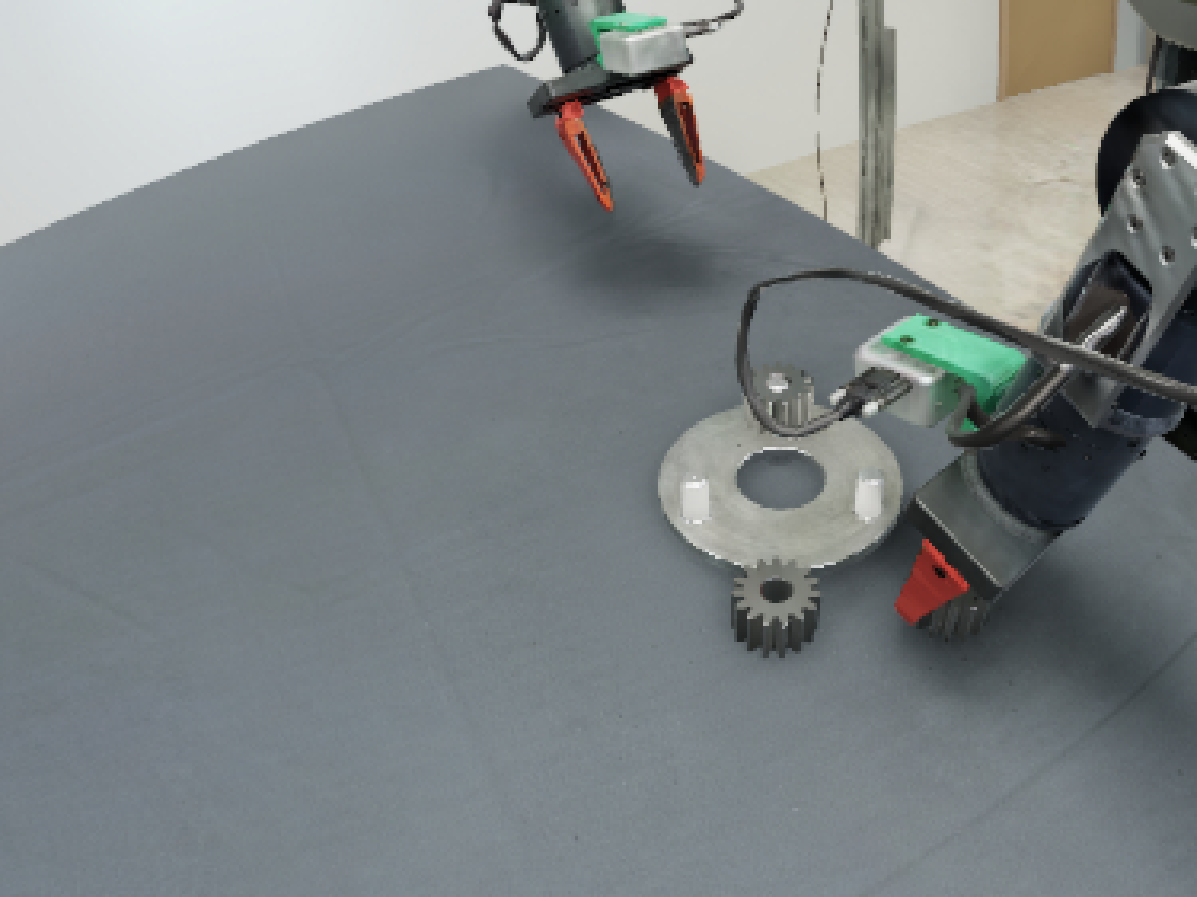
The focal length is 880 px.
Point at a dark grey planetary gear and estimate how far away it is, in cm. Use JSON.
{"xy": [786, 614], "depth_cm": 37.2}
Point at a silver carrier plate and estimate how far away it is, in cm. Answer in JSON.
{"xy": [719, 509], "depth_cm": 45.6}
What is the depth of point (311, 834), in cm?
35.9
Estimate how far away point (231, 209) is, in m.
1.011
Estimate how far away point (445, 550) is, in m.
0.486
